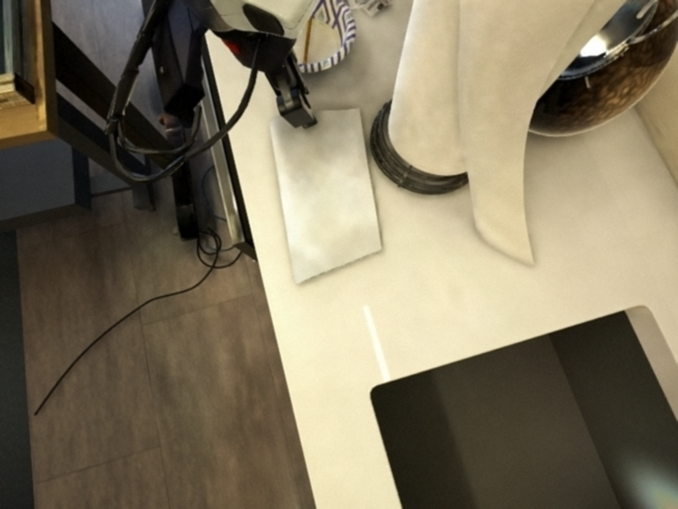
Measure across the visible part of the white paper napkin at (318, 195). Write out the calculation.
True size: about 12.7 cm
Opposite edges: (281, 201), (371, 187)
Size in pixels = sqrt((371 - 281)^2 + (201 - 187)^2) = 91 px
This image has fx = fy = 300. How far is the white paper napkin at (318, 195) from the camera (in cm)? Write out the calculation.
Depth = focal length * true size / size in pixels = 300 * 12.7 / 91 = 41.9 cm
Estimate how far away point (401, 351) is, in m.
0.39
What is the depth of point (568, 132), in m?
0.40
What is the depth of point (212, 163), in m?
1.39
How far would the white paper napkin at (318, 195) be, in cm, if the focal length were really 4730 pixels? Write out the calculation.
Depth = focal length * true size / size in pixels = 4730 * 12.7 / 91 = 660.1 cm
